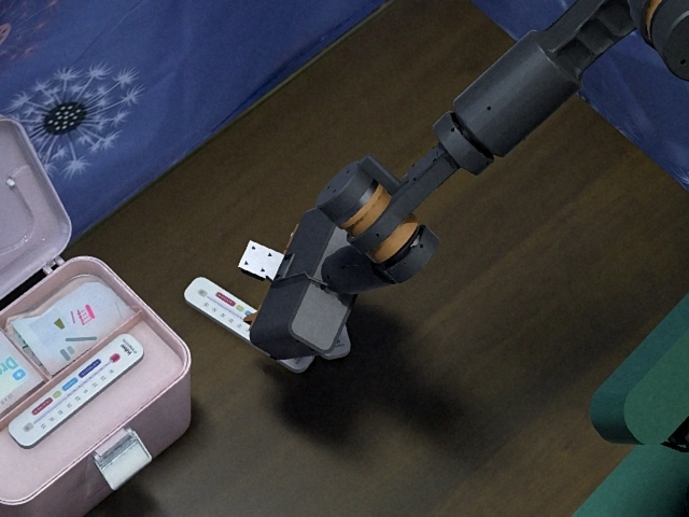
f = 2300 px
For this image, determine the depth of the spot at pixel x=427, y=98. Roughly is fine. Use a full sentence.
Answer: The camera is separated from the spot at pixel x=427, y=98 by 8 feet.
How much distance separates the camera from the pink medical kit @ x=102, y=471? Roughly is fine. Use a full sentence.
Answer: The pink medical kit @ x=102, y=471 lies at roughly 7 feet from the camera.
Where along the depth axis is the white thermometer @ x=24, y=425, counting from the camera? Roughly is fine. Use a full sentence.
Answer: The white thermometer @ x=24, y=425 sits 7 feet from the camera.
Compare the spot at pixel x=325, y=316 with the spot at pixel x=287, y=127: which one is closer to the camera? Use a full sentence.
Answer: Between the spot at pixel x=287, y=127 and the spot at pixel x=325, y=316, the nearer to the camera turns out to be the spot at pixel x=325, y=316.
